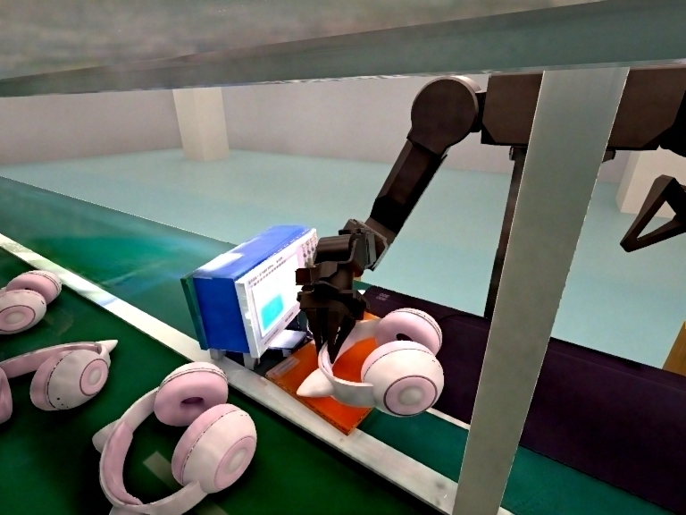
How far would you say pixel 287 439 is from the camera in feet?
1.583

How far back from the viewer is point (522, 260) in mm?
251

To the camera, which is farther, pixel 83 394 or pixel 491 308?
pixel 491 308

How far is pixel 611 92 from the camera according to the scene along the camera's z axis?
0.194m

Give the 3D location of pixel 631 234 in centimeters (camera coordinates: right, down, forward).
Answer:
(30.6, -2.4, 35.8)

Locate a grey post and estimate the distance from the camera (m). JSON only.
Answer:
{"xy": [541, 261], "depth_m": 0.244}

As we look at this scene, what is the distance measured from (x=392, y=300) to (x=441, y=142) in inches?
14.77

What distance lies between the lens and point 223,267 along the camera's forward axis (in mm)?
586

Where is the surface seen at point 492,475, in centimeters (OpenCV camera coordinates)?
(14.8, 21.5, 33.4)

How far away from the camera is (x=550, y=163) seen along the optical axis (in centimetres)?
22.1

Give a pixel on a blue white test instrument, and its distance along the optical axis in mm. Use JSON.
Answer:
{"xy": [251, 319], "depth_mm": 546}

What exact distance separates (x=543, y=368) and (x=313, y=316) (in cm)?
43.0

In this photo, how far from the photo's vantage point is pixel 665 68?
471 millimetres

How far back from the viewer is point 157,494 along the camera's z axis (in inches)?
16.27

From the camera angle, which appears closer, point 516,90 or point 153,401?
point 153,401

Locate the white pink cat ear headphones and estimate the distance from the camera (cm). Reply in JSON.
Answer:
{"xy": [411, 386], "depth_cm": 38.5}

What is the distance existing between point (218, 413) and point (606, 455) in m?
0.516

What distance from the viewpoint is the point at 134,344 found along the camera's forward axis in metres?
0.677

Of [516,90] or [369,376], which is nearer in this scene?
[369,376]

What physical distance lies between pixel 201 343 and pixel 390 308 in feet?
1.341
